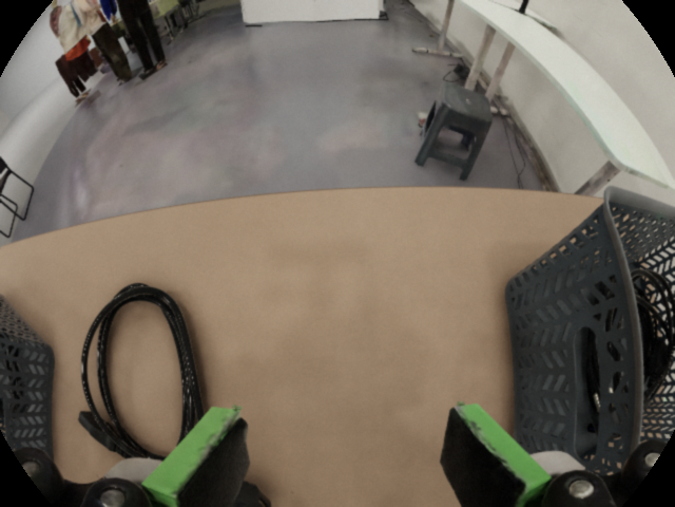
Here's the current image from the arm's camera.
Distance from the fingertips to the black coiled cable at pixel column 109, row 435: 22.7 cm.
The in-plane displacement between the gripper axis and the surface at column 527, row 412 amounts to 14.3 cm to the right and 6.4 cm down.
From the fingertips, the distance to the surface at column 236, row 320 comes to 15.0 cm.
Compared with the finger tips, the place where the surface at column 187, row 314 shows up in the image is higher.
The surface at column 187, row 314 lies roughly 18.1 cm from the fingertips.
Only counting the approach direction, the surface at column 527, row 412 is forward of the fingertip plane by 7.8 cm.
